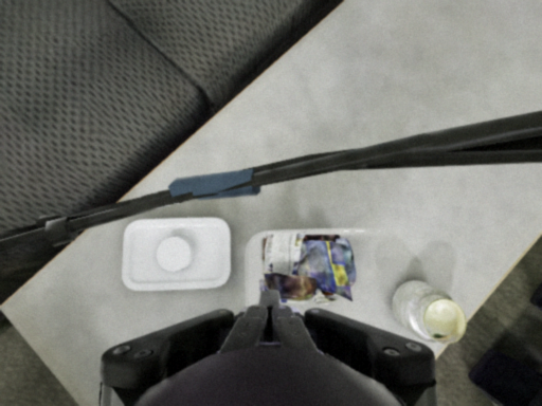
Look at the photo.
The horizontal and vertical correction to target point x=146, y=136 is 0.253 m to the left and 0.245 m up.
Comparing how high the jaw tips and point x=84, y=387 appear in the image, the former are higher.
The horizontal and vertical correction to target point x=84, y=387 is 0.288 m to the left and 0.185 m down.
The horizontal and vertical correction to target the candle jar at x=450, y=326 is 0.256 m to the right and 0.079 m down.
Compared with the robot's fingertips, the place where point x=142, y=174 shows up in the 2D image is higher.
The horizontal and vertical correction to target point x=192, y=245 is 0.120 m to the left and 0.033 m up.
